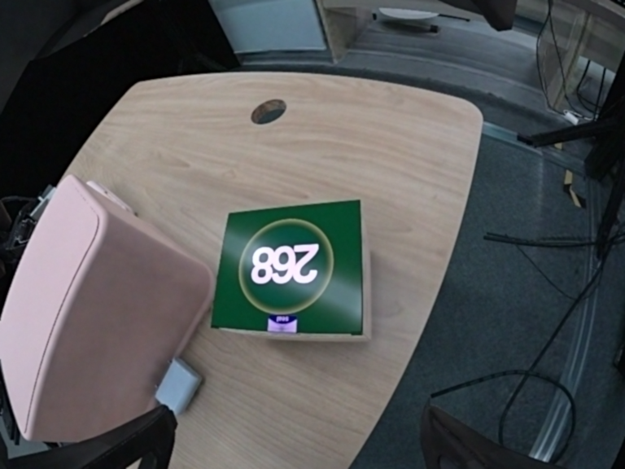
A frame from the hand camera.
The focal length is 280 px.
Range to the square box near (273, 252)?
1: 60.2 cm 2: 30.1 cm 3: 15.1 cm
3
Range to the surface at (439, 405)?
1: 40.1 cm 2: 91.0 cm 3: 60.4 cm 4: 136.9 cm
3
Range to the surface at (310, 47)?
1: 391.3 cm 2: 691.9 cm 3: 125.2 cm 4: 221.3 cm
3
Range to the surface at (216, 109)?
1: 36.4 cm 2: 362.1 cm 3: 168.4 cm 4: 78.3 cm
1
Range to the surface at (415, 360)?
1: 24.3 cm 2: 14.6 cm 3: 67.9 cm 4: 40.6 cm
3
Range to the surface at (457, 244)?
1: 277.7 cm 2: 181.8 cm 3: 119.1 cm 4: 78.0 cm
4
The surface at (76, 139) and the surface at (413, 96): which is further from the camera?
1: the surface at (76, 139) 2: the surface at (413, 96)
1
Please compute the straight-line distance between the square box near (273, 252) and the surface at (413, 96).
1: 17.8 cm 2: 25.1 cm
2
